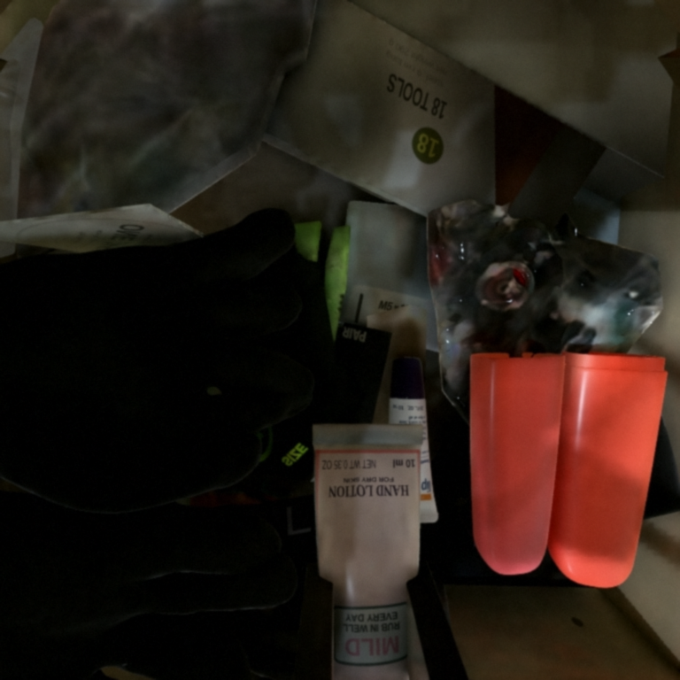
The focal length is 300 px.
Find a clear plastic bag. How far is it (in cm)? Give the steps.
Pixel: (487, 268)
Edges: (436, 316), (661, 289)
Apparent span = sqrt((661 - 436)**2 + (316 - 289)**2) = 227 px
Physical span ~ 12.0 cm
Depth = focal length * physical span / apparent span = 300 * 12.0 / 227 = 15.9 cm
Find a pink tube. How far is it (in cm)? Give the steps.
Pixel: (374, 516)
Edges: (316, 552), (418, 552)
Apparent span = 418 - 316 = 102 px
Physical span ~ 2.6 cm
Depth = focal length * physical span / apparent span = 300 * 2.6 / 102 = 7.6 cm
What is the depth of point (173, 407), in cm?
10.7
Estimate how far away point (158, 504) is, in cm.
10.8
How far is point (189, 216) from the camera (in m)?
0.188
